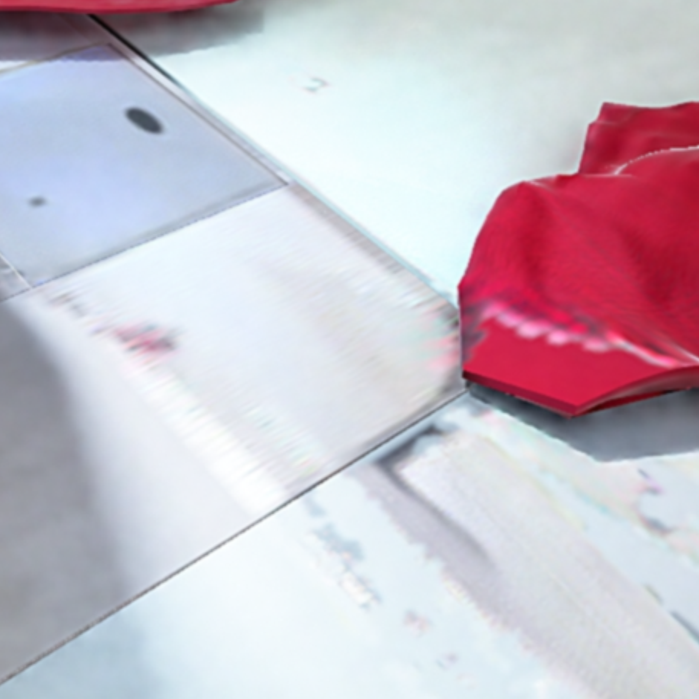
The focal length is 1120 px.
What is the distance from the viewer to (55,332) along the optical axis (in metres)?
0.184

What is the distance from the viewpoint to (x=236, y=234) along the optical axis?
0.205 meters

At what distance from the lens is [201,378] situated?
17.9cm

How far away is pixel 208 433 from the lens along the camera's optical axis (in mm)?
172

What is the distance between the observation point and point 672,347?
0.586 feet

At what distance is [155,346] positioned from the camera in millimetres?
184

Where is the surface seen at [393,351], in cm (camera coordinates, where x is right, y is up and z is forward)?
(0.7, 0.0, 18.7)

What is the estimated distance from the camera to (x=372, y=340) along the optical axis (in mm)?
188

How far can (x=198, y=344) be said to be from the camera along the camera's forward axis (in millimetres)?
185

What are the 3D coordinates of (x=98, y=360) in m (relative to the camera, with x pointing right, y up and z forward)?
(-0.040, -0.002, 0.181)

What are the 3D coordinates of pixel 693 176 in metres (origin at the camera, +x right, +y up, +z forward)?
(0.060, 0.030, 0.194)

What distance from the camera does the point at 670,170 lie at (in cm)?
19.8

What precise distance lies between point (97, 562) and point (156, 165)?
91mm

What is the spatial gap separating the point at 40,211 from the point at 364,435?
7.7cm
